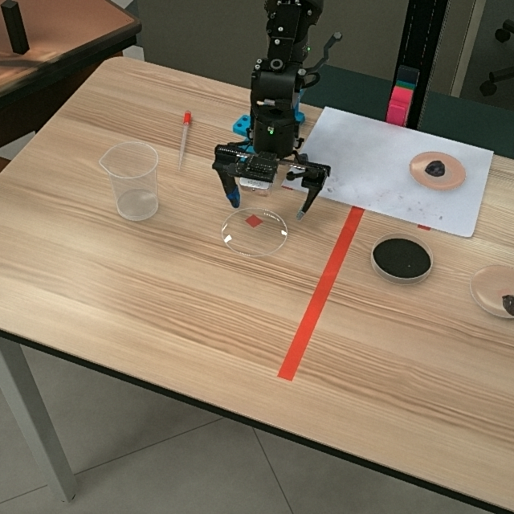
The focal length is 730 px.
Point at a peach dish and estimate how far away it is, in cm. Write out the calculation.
Position in the image: (457, 172)
Edges: (408, 171), (465, 171)
Size in the image = 465 - 408 = 57 px
Actual size ~ 9.2 cm
Distance from the camera = focal length * actual size / size in the image = 730 * 9.2 / 57 = 117.8 cm
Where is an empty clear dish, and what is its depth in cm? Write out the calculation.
Position in the image: (245, 227)
Edges: (221, 232), (287, 232)
Size in the image = 287 - 221 = 66 px
Actual size ~ 9.6 cm
Distance from the camera = focal length * actual size / size in the image = 730 * 9.6 / 66 = 106.2 cm
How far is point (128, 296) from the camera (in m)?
0.980
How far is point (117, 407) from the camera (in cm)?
170.1
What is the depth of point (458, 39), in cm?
174.3
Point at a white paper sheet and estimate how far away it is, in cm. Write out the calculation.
Position in the image: (377, 189)
Edges: (302, 146), (482, 195)
Size in the image = sqrt((482 - 302)**2 + (195 - 146)**2) = 187 px
Actual size ~ 29.8 cm
Distance from the camera = focal length * actual size / size in the image = 730 * 29.8 / 187 = 116.3 cm
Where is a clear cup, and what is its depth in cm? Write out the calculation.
Position in the image: (137, 197)
Edges: (122, 143), (150, 216)
Size in the image = sqrt((150 - 122)**2 + (216 - 143)**2) = 78 px
Actual size ~ 11.3 cm
Distance from the camera = focal length * actual size / size in the image = 730 * 11.3 / 78 = 105.8 cm
